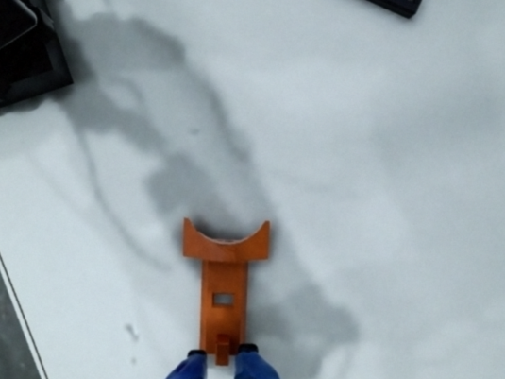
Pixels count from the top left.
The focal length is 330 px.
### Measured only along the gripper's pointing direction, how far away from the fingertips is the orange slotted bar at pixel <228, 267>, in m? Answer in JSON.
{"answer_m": 0.03}

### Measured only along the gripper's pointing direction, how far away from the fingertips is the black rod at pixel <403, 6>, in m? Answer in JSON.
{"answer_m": 0.03}

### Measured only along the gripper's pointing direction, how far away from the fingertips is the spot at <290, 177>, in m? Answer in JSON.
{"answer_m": 0.04}

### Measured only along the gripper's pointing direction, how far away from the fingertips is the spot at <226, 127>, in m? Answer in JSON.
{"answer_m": 0.04}

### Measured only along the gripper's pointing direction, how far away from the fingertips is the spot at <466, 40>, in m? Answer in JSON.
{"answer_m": 0.04}

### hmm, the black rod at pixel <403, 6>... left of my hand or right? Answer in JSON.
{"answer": "right"}

